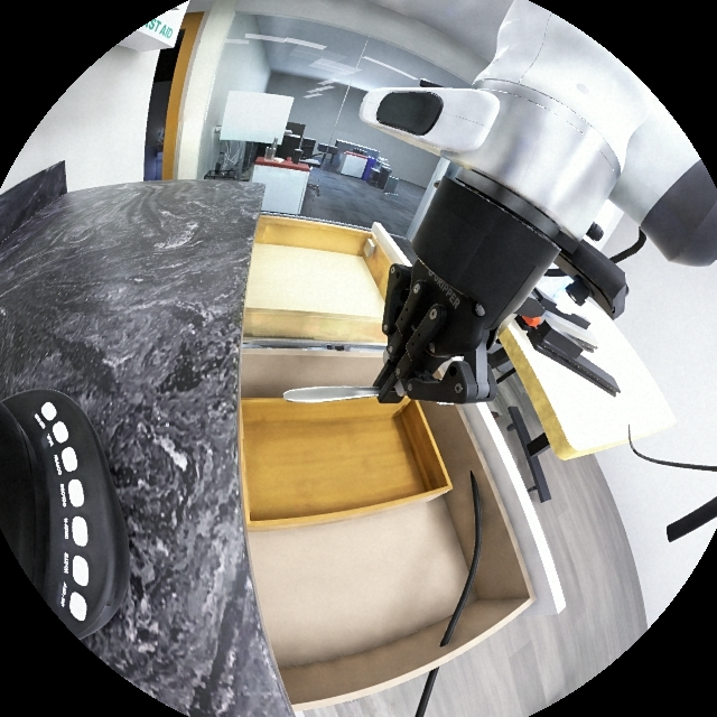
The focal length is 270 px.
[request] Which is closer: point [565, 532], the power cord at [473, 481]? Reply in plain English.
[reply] The power cord at [473, 481], I think.
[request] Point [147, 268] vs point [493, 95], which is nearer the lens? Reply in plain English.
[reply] It looks like point [493, 95] is nearer.
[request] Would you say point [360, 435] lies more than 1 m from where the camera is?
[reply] no
